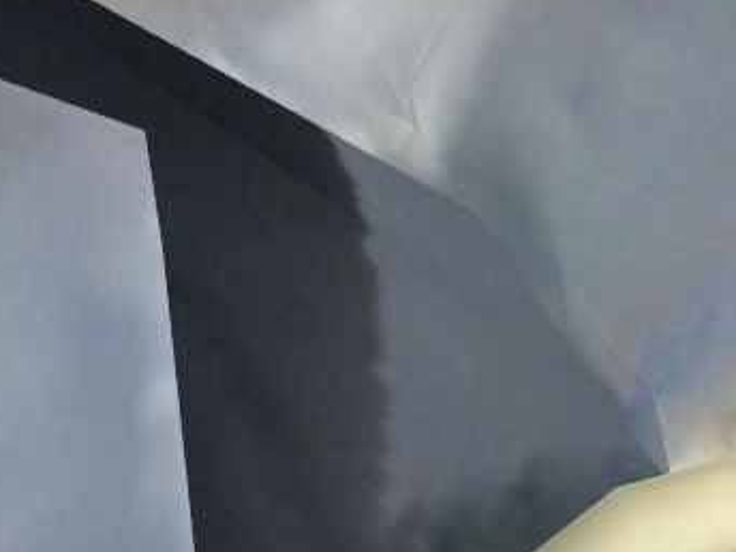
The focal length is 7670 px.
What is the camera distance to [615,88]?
536 millimetres

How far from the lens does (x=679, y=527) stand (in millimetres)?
494

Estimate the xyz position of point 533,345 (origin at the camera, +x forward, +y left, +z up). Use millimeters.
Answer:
(575, -12, -5)

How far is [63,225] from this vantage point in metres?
0.539

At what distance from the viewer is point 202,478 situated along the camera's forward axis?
56.4 cm

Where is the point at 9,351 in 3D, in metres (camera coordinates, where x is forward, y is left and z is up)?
(0.534, 0.025, -0.005)

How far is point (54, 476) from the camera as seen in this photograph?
1.739 feet

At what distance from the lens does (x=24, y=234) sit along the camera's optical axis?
1.767 ft

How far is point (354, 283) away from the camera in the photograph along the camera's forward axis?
58.0cm

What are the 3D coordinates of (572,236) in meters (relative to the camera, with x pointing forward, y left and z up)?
(0.534, -0.014, 0.003)

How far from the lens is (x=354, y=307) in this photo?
1.901 ft

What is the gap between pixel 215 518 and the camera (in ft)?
1.841
